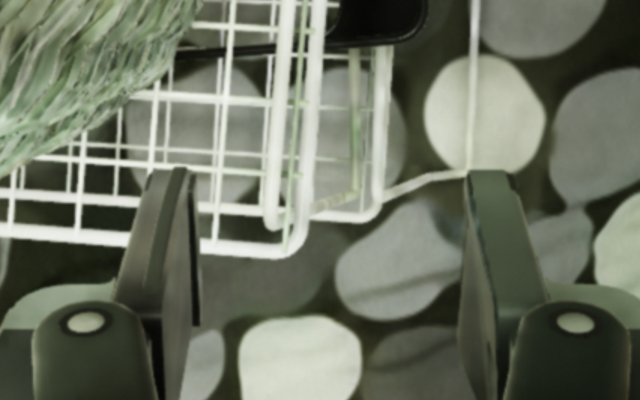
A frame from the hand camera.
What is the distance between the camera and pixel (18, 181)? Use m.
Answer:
0.840
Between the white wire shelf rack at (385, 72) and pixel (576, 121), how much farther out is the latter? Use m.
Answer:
0.160
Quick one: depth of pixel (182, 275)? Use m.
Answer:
0.163
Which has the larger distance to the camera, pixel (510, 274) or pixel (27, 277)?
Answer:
pixel (27, 277)
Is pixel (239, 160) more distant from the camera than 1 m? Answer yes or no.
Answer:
No.
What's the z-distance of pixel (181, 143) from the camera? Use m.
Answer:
0.801
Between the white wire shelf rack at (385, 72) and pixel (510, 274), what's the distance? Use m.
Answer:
0.482
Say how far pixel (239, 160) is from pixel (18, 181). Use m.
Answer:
0.158
